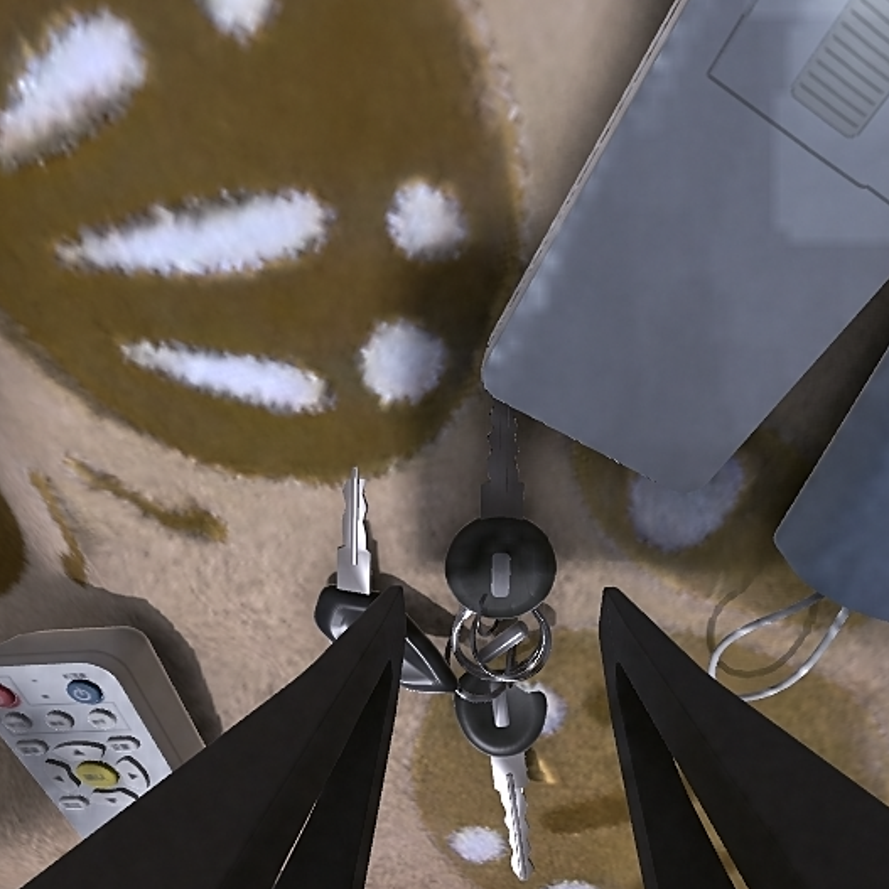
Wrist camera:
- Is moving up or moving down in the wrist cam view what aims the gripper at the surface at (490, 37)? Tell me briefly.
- Looks like up.
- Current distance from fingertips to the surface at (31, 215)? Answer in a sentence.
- Distance is 13cm.
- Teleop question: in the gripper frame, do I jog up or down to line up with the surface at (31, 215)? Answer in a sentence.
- For pointing at the surface at (31, 215), the required vertical shift in the gripper's frame is up.
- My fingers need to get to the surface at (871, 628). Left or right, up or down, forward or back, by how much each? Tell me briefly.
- 10cm right, 2cm down and 1cm forward from the fingertips.
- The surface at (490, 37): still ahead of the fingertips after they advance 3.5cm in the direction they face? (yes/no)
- No.
